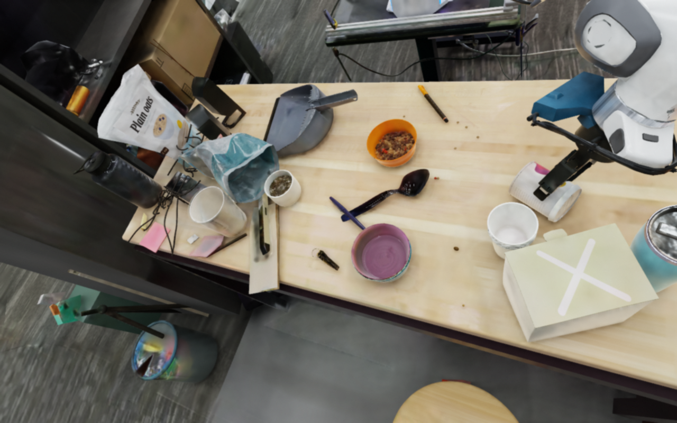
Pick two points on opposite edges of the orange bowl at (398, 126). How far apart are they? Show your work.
Real size ~ 11.9 cm
Edges: (391, 119), (391, 166)
Size in the image = 166 - 119 = 47 px
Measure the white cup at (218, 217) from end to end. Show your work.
Real size ~ 14.5 cm
Edges: (195, 194), (236, 235)
Size in the image = sqrt((236 - 195)**2 + (235 - 194)**2) = 58 px
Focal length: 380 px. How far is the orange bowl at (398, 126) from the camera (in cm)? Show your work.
Distance from the camera = focal length * real size / size in the image = 380 * 11.9 / 47 = 96.2 cm
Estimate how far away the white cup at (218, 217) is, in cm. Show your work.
Distance from the camera = focal length * real size / size in the image = 380 * 14.5 / 58 = 95.0 cm
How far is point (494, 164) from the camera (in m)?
0.816
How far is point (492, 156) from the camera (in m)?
0.826
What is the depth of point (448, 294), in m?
0.729
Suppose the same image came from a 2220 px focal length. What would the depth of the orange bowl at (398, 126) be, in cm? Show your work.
Distance from the camera = focal length * real size / size in the image = 2220 * 11.9 / 47 = 562.1 cm
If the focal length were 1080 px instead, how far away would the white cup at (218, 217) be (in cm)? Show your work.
Distance from the camera = focal length * real size / size in the image = 1080 * 14.5 / 58 = 270.0 cm
